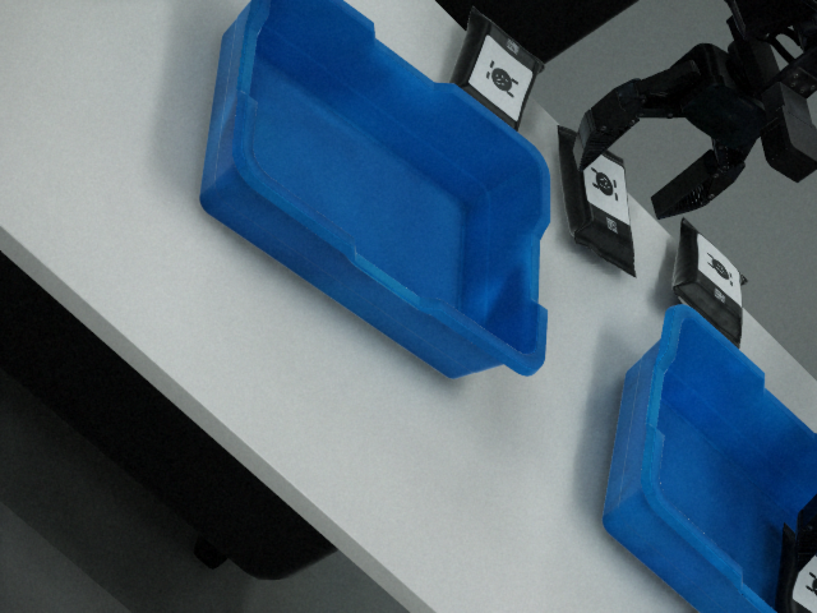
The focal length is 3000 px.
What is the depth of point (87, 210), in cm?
211.7
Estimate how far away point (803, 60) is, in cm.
246.2
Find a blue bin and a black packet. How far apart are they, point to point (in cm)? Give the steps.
Blue bin: pixel (350, 137), depth ≈ 239.5 cm
Black packet: pixel (612, 231), depth ≈ 257.4 cm
Gap across the image ≈ 22.8 cm
Depth gap = 257.4 − 239.5 = 17.9 cm
Straight-line distance = √(gap across the image² + depth gap²) = √(22.8² + 17.9²) = 29.0 cm
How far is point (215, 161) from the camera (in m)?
2.213
